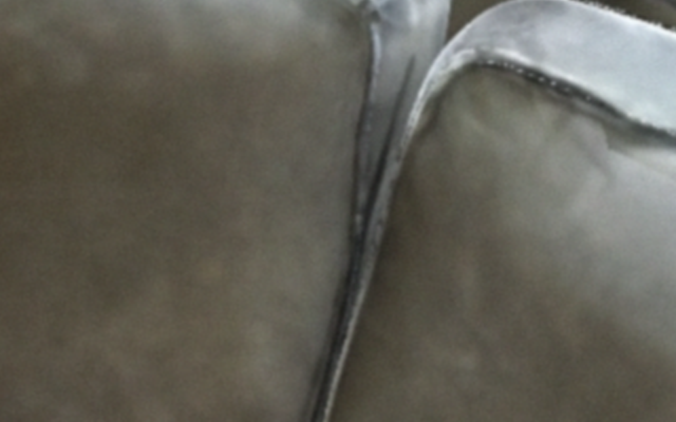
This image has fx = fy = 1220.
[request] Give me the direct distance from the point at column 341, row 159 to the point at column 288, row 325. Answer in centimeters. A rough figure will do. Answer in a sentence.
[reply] The vector from the point at column 341, row 159 to the point at column 288, row 325 has a length of 12 centimeters.
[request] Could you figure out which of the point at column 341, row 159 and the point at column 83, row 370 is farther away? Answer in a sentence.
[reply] Measured from the camera, the farther of the point at column 341, row 159 and the point at column 83, row 370 is the point at column 83, row 370.
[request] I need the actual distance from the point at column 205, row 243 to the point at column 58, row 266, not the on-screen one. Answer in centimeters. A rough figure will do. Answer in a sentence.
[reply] A string stretched from the point at column 205, row 243 to the point at column 58, row 266 would measure 11 centimeters.
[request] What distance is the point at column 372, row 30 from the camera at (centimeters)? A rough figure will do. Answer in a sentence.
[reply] The distance from the camera to the point at column 372, row 30 is 66 centimeters.
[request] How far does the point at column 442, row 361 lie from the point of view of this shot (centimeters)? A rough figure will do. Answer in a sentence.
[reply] Looking through the camera, the point at column 442, row 361 is about 67 centimeters away.
